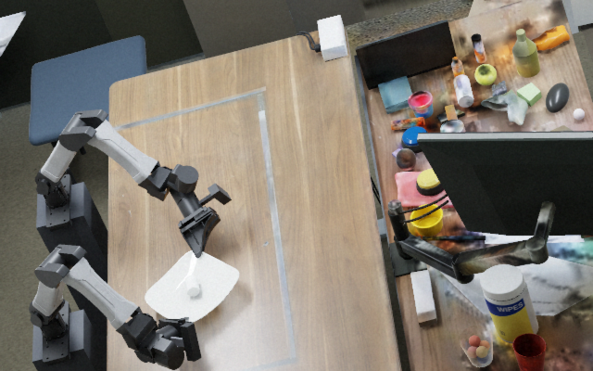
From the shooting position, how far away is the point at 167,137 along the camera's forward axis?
197.43 inches

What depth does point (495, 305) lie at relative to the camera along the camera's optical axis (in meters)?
4.120

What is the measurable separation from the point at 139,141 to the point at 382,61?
0.739m

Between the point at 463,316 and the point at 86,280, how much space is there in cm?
92.9

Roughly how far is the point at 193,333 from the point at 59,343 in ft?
1.529

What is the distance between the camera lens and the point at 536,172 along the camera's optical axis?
13.433 ft

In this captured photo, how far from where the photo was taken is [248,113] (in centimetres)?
499.5

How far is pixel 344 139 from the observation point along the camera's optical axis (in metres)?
4.809

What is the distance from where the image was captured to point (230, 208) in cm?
473.5

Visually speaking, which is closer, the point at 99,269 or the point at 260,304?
the point at 260,304

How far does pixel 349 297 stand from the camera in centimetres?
438.6

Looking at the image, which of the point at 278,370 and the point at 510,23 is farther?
the point at 510,23

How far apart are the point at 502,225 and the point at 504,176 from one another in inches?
8.10

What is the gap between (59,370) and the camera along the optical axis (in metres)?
4.556

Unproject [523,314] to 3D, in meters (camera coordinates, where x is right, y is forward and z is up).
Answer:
(0.537, 4.139, -0.306)

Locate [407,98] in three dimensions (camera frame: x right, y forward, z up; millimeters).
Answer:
(311, 4900, 243)

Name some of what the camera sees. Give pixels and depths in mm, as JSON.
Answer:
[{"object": "blue-grey case", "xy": [396, 89], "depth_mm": 4941}, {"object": "clear cup", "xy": [478, 358], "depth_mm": 4147}, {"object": "white square plate", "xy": [184, 305], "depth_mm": 4465}, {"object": "red cup", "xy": [527, 343], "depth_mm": 4106}, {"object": "white wipes canister", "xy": [507, 305], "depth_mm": 4107}, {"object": "black rectangular panel", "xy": [435, 44], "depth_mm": 4894}]

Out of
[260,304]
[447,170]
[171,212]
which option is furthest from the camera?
[171,212]
